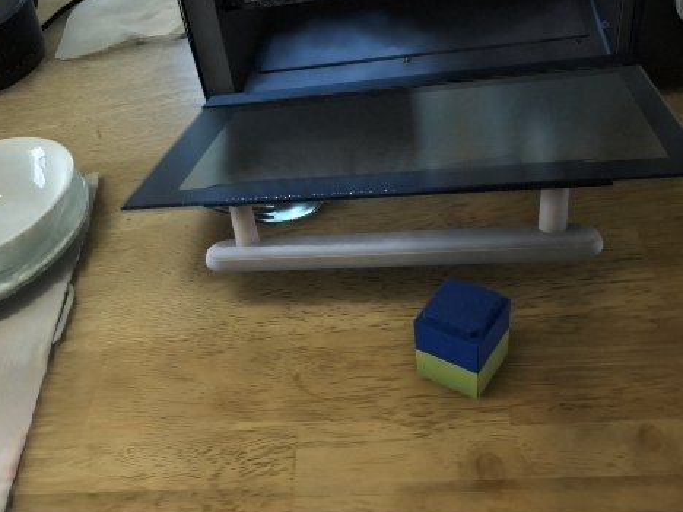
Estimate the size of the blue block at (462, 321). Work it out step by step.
Real size ≈ 3.7 cm
Edge pixels: (446, 361), (477, 285)
Size in pixels = √((477 − 446)² + (361 − 285)²) = 82 px
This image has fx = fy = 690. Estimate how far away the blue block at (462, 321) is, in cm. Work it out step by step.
Depth = focal length × real size ÷ size in pixels = 690 × 3.7 ÷ 82 = 31.1 cm
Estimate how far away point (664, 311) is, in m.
0.34
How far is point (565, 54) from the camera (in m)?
0.46
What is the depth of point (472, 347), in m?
0.30
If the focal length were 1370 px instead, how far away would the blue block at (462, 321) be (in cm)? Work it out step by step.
Depth = focal length × real size ÷ size in pixels = 1370 × 3.7 ÷ 82 = 61.8 cm
